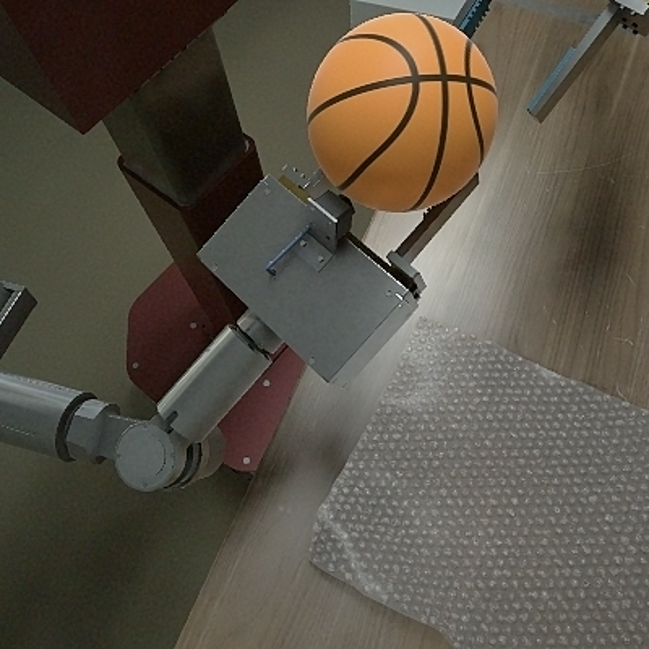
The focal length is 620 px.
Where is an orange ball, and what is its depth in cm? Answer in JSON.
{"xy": [427, 137], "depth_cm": 34.9}
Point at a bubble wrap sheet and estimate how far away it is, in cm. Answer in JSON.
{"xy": [515, 547], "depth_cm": 57.1}
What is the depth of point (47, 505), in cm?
148.9
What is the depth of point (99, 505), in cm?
147.8
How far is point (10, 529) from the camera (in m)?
1.473
